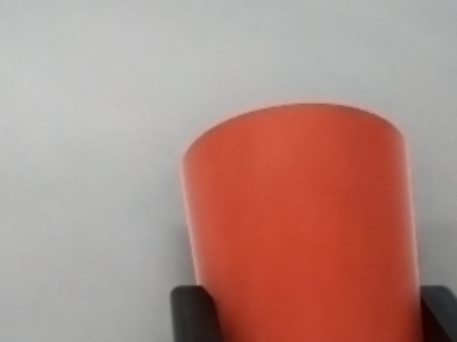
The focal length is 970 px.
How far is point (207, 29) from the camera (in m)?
0.237
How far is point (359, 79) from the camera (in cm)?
22.6
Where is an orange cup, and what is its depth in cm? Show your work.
Position in the image: (309, 316)
Edges: (215, 303), (418, 283)
Apparent size = √((418 - 215)² + (303 - 283)²) = 204 px
Real size ≈ 3.2 cm
Distance = focal length · real size / apparent size = 970 · 3.2 / 204 = 15.2 cm
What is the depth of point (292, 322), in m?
0.146
